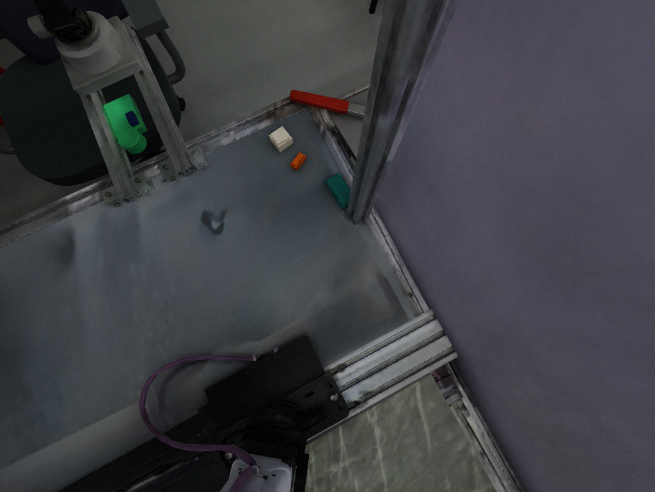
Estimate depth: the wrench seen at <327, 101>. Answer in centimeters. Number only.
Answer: 60.7
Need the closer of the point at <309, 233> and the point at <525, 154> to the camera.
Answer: point at <525, 154>
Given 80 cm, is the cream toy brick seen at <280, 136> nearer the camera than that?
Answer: Yes
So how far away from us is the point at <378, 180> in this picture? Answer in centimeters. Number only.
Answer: 39.4
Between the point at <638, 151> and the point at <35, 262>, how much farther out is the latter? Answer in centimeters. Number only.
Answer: 39.8
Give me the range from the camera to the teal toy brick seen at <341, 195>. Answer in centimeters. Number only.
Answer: 56.0
